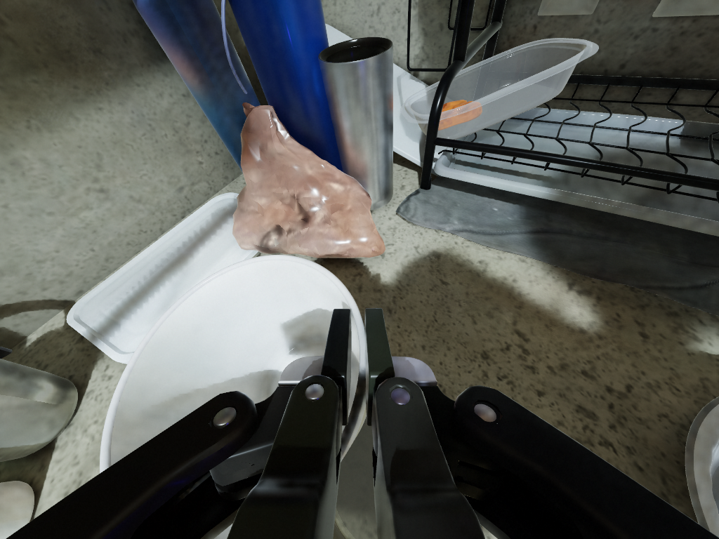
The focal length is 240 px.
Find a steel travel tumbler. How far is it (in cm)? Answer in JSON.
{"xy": [371, 104], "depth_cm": 25.6}
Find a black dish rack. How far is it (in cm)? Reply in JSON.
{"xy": [458, 57], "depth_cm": 29.8}
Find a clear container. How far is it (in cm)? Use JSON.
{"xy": [527, 67], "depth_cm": 39.0}
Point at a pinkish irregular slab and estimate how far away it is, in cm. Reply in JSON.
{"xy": [295, 181], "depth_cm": 30.3}
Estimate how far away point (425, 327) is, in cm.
26.4
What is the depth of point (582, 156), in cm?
34.4
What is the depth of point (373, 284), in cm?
30.3
